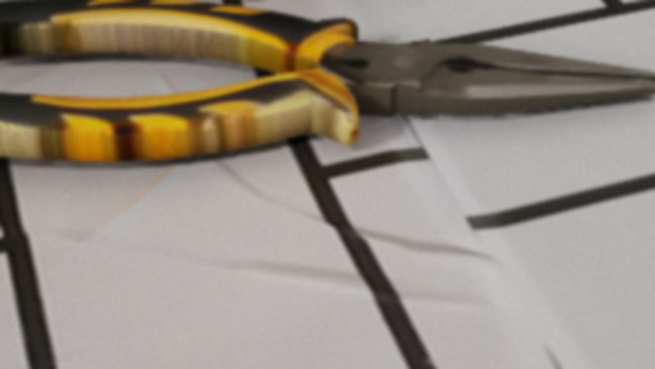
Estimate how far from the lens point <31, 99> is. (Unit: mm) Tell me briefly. 284 millimetres, roughly.
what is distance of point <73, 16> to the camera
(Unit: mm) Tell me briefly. Close to 310 millimetres.
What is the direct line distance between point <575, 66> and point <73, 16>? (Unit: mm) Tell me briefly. Looks like 121 millimetres.
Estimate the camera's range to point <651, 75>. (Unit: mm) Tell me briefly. Depth: 297 millimetres.
